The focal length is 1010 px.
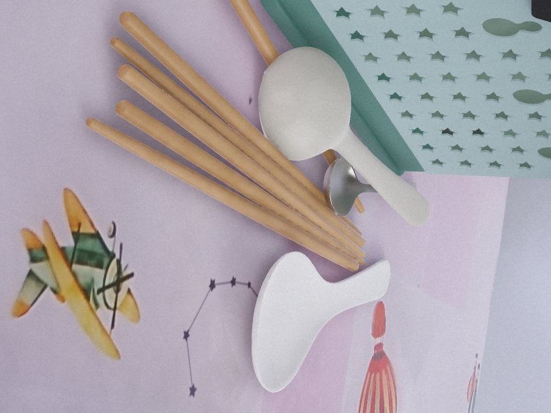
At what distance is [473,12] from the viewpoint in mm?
435

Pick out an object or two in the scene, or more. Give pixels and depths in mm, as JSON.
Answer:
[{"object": "small metal teaspoon", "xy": [336, 182], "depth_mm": 537}, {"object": "off-white spoon", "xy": [299, 83], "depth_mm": 464}, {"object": "white utensil", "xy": [283, 327], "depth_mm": 493}]

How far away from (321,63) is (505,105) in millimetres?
99

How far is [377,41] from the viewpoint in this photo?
0.476 meters

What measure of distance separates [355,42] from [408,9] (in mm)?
40

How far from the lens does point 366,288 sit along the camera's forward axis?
57.9 centimetres

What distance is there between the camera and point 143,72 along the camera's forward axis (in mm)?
383

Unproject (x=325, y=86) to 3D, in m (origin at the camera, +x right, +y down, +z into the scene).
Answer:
(0.023, -0.056, 0.471)

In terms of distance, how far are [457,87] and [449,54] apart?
0.101 ft

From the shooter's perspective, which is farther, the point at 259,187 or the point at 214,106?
the point at 259,187

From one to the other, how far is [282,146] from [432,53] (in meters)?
0.082

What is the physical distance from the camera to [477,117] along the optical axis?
1.714 ft

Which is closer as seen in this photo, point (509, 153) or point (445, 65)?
point (445, 65)

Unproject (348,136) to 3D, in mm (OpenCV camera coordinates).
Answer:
(36, -35, 507)

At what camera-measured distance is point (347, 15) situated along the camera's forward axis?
0.492m

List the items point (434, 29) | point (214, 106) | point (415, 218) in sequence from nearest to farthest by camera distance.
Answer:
point (214, 106)
point (434, 29)
point (415, 218)

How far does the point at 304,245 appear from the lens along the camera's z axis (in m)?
0.508

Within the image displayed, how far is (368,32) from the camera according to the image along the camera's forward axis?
0.471 meters
